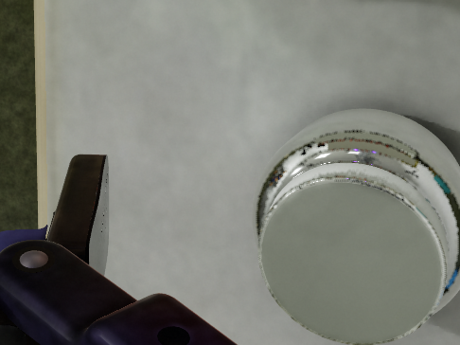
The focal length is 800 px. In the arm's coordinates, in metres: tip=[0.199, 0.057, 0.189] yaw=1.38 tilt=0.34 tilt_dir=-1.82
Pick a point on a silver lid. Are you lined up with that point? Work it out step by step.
Silver lid: at (354, 260)
Spot straight below the gripper: (385, 27)
Offset right in the picture ≈ 0.004 m
Offset up in the picture ≈ -0.067 m
Picture right, in the arm's axes = (cos(yaw), sin(yaw)) = (cos(1.38), sin(1.38)) = (0.190, 0.982)
Picture up, in the arm's axes = (-sin(yaw), cos(yaw)) = (-0.982, 0.190)
Move = offset right × picture right + offset up × picture up = 0.004 × (0.190, 0.982) + (-0.067) × (-0.982, 0.190) = (0.067, -0.009) m
Target = tip + move = (0.199, 0.057) + (0.067, -0.009) = (0.266, 0.048) m
Length of the move = √(0.067² + (-0.009)²) = 0.068 m
Lined up (within 0.02 m)? 0.068 ≥ 0.02, so no
